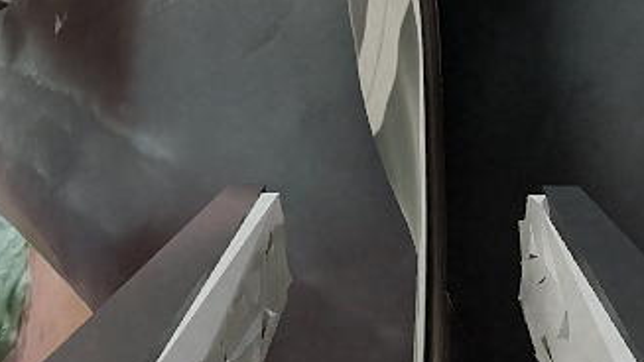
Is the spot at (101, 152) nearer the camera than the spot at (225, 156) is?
No
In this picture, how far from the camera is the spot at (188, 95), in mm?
184mm
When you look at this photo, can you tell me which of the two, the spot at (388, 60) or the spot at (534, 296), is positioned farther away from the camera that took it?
The spot at (388, 60)
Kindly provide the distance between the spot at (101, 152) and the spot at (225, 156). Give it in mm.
72mm
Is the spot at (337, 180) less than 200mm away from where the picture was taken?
Yes
